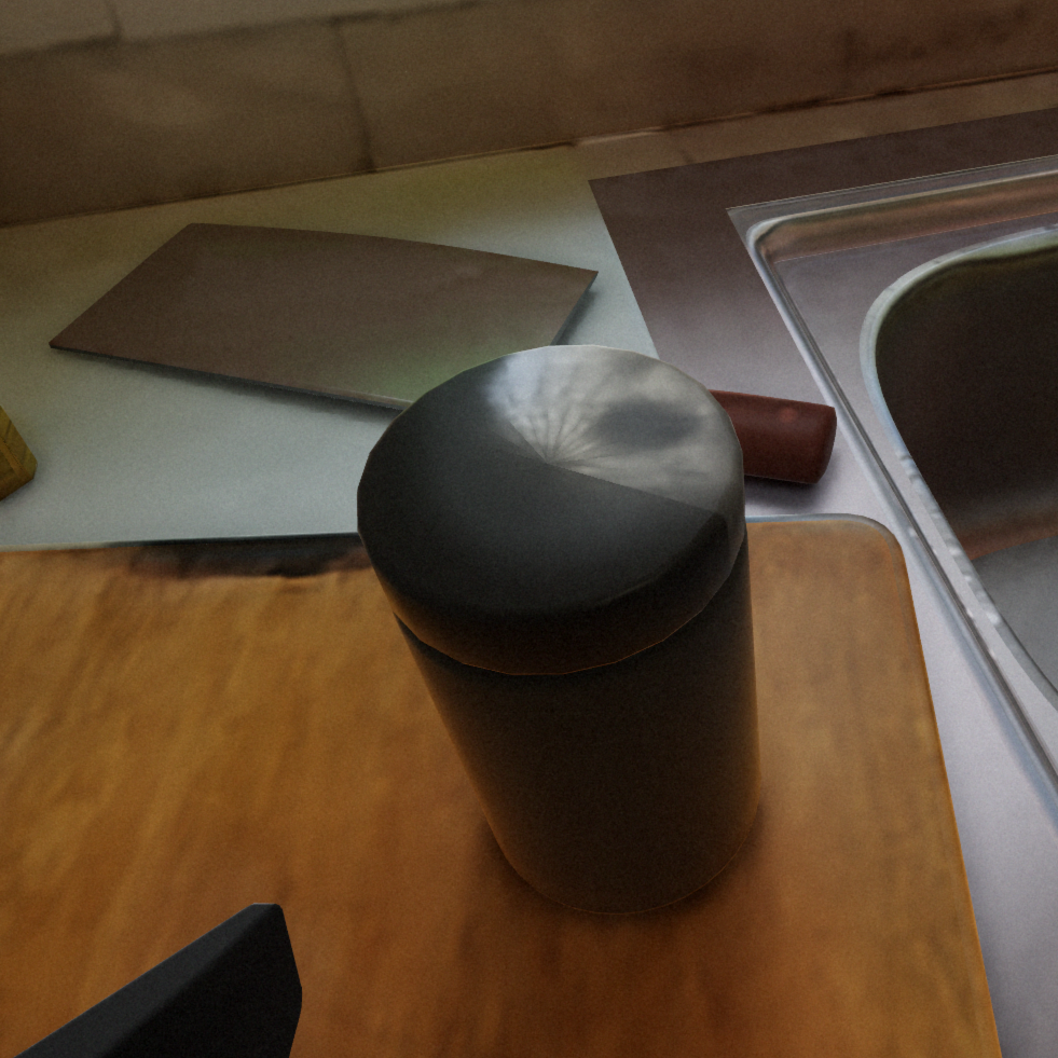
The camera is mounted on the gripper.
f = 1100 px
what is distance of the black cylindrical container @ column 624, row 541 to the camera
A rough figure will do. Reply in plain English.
Approximately 16 cm.
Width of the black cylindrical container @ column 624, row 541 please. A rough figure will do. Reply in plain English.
Around 6 cm across.
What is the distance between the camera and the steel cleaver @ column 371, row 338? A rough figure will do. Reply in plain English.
Roughly 40 cm from the viewpoint.
